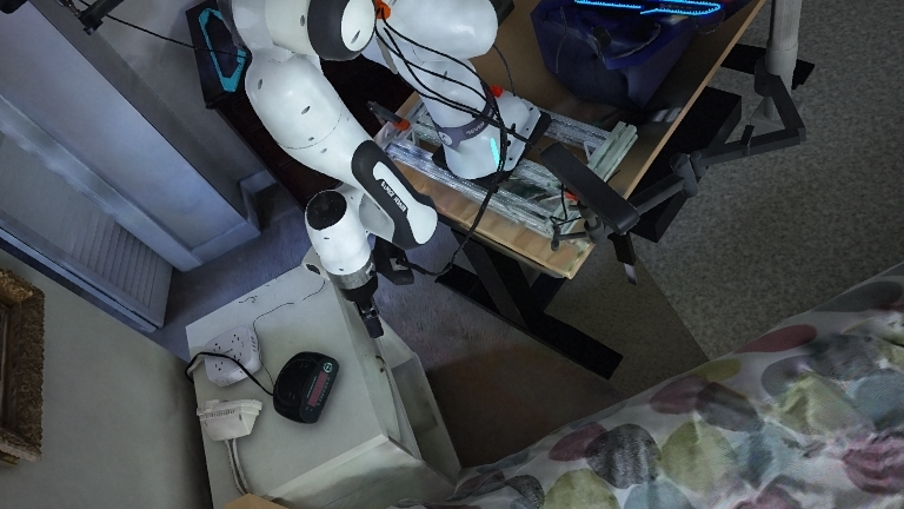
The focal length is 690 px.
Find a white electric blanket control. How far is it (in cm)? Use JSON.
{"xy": [237, 421], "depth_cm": 132.6}
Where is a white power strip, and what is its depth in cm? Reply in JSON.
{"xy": [233, 339], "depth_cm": 143.9}
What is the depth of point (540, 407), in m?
1.915
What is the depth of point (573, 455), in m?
1.401
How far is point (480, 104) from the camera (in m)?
1.279
